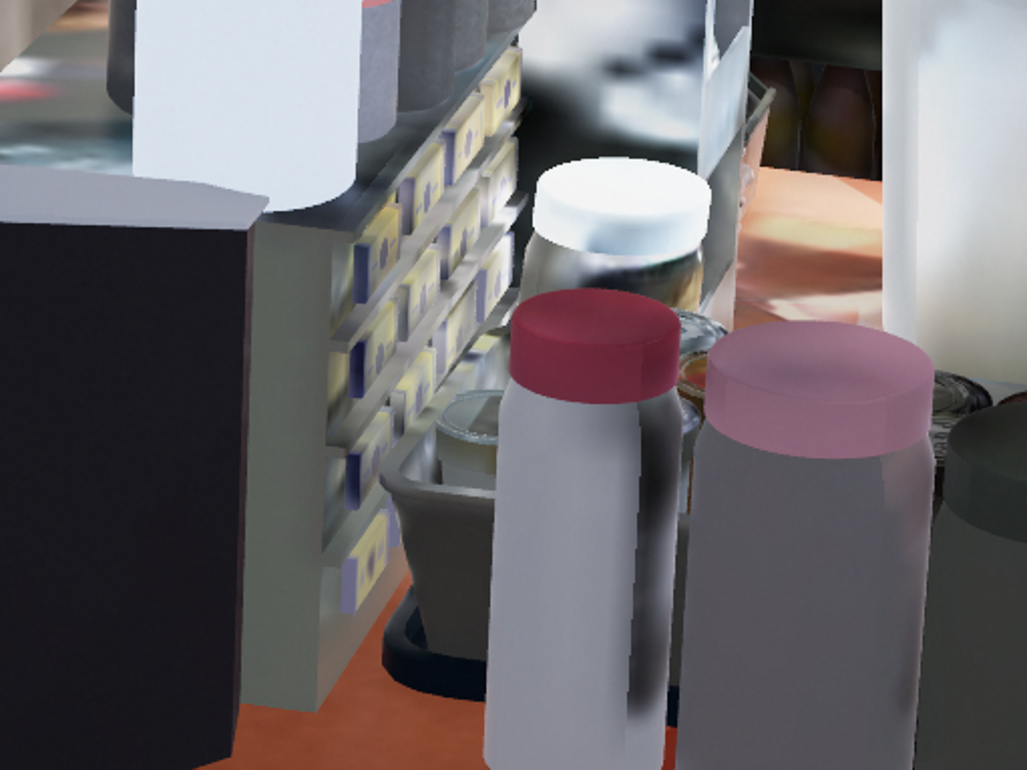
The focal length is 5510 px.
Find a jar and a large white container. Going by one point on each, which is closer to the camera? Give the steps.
Jar: pixel (841, 644), depth ≈ 214.1 cm
Large white container: pixel (1011, 59), depth ≈ 260.1 cm
Comparison: 214.1 < 260.1
Closer to the camera: jar
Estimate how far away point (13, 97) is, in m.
2.337
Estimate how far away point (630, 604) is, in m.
2.176
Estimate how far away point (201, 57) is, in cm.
219.7
